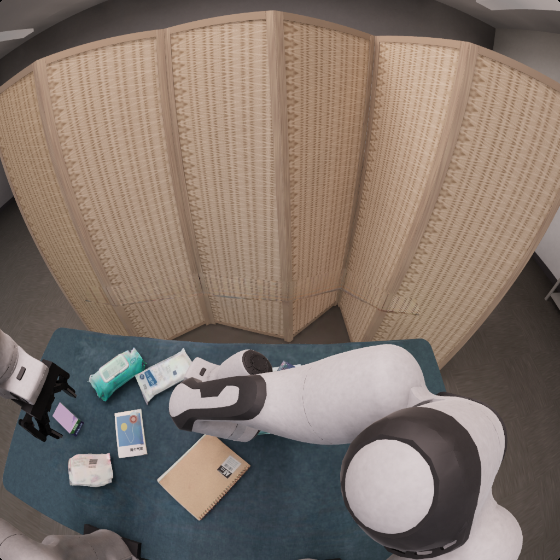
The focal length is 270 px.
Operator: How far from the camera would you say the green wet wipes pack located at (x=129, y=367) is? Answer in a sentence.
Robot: Relative to the camera, the green wet wipes pack located at (x=129, y=367) sits at a depth of 725 mm.
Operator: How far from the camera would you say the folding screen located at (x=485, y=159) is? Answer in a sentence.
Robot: Relative to the camera, the folding screen located at (x=485, y=159) sits at a depth of 662 mm.
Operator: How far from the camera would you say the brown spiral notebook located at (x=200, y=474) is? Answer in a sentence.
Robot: Relative to the camera, the brown spiral notebook located at (x=200, y=474) sits at a depth of 559 mm.
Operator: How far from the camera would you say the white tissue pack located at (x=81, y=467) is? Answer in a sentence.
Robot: Relative to the camera, the white tissue pack located at (x=81, y=467) sits at a depth of 487 mm.
